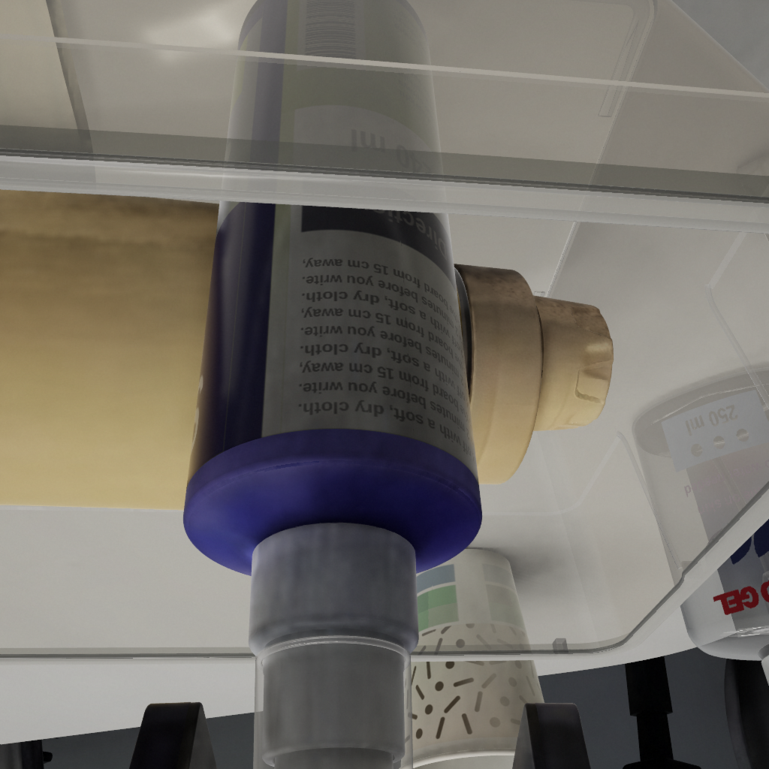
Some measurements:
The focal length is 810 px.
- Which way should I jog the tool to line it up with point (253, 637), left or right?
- Left
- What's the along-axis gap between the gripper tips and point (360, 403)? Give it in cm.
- 3.6 cm
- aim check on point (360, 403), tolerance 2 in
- Yes
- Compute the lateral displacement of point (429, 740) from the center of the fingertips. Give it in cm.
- Right 2.5 cm
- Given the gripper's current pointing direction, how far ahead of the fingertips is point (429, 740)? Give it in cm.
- 15.5 cm
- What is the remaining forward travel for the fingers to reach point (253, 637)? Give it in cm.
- 1.3 cm
